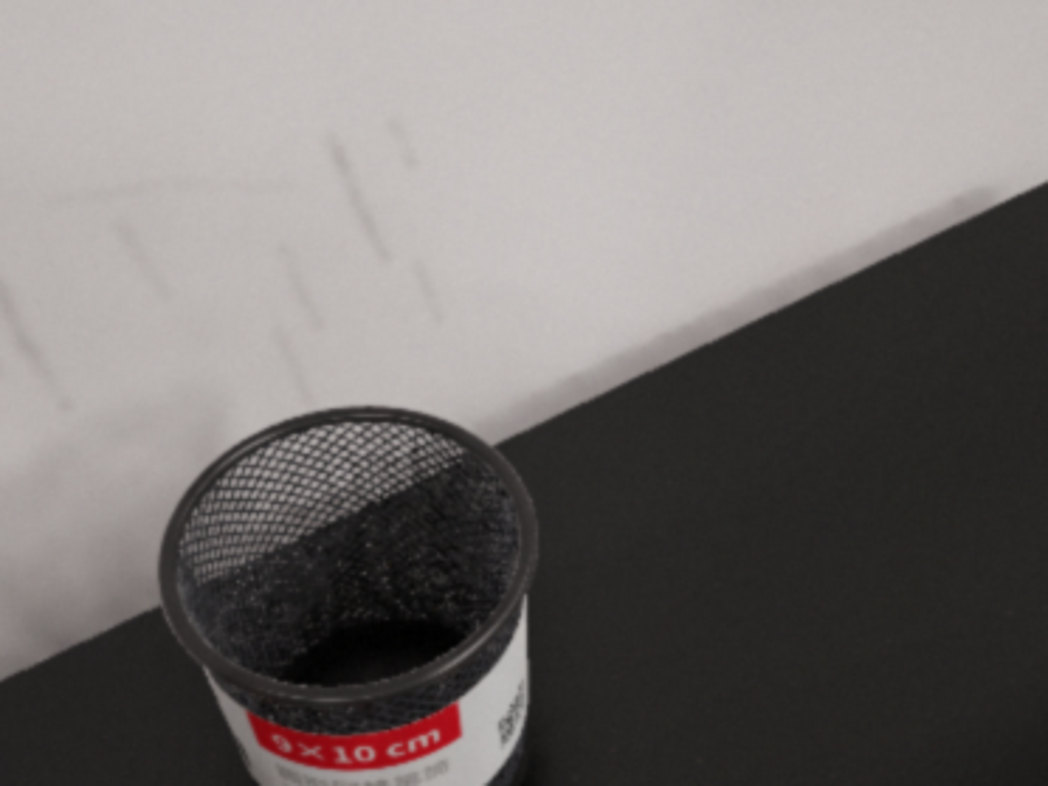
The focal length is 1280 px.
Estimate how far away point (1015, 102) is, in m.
0.562
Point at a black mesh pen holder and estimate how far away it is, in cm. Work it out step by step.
Location: (443, 759)
Opposite edges: (222, 713), (537, 550)
Size in pixels = sqrt((537 - 222)^2 + (713 - 550)^2) = 355 px
Physical size: about 8.5 cm
Depth = focal length * physical size / size in pixels = 1280 * 8.5 / 355 = 30.6 cm
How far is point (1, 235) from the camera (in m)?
0.334
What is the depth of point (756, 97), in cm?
46.4
